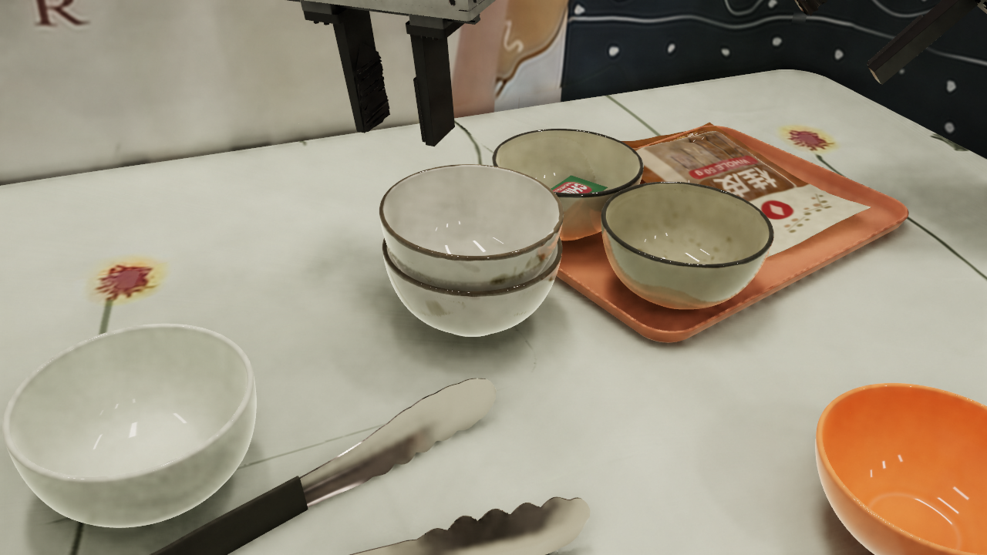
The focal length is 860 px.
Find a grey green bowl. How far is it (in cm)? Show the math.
Location: (696, 267)
Edge pixels: (603, 245), (771, 245)
Apparent span = 771 − 603 = 168 px
Real span ≈ 10.7 cm
Depth = focal length × real span ÷ apparent span = 860 × 10.7 ÷ 168 = 54.8 cm
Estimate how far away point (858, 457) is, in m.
0.457
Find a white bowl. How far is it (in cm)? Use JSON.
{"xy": [70, 438], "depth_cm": 44.8}
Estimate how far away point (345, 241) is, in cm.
66.0
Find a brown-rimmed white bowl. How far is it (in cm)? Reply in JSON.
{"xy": [421, 301], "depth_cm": 51.9}
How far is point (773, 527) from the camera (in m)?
0.438
